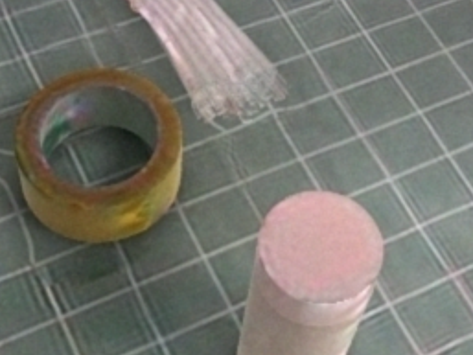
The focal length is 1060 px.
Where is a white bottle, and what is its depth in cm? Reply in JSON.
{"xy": [293, 352], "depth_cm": 53.8}
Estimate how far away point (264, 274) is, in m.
0.499
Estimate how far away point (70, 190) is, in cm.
64.3
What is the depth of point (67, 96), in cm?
68.5
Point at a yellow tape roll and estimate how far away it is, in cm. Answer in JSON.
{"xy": [76, 113], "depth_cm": 70.7}
